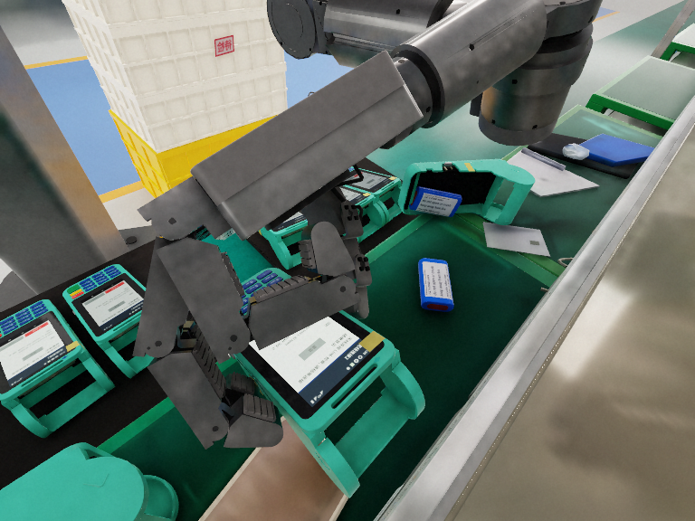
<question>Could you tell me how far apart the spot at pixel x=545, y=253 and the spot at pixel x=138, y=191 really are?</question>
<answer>About 1857 mm</answer>
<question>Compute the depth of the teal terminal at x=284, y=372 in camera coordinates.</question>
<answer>About 211 mm</answer>
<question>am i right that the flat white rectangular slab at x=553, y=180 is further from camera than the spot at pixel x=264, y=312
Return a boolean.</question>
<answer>True</answer>
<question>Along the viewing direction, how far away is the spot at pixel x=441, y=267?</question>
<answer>About 406 mm</answer>
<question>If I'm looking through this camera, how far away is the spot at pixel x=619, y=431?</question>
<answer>About 225 mm</answer>
